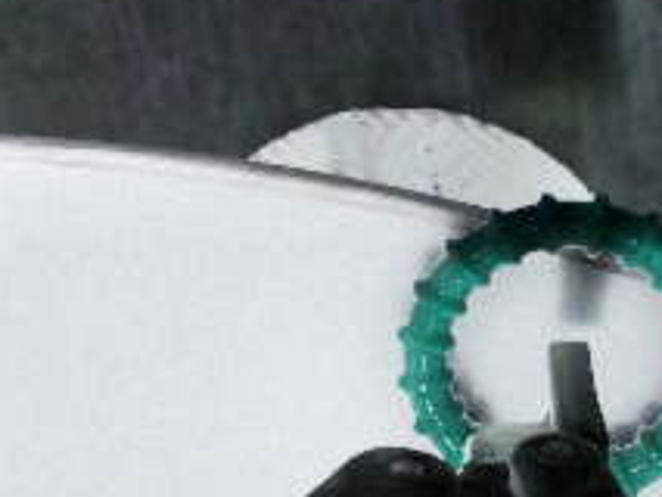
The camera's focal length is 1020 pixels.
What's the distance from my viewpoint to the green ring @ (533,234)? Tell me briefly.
17.6 cm, roughly.
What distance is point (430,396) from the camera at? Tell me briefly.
18.8 cm, roughly.
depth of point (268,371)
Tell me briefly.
Roughly 20.3 cm from the viewpoint.
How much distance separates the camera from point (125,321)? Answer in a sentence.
Its depth is about 20.4 cm.
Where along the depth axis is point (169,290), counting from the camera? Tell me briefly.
Depth: 20.1 cm.
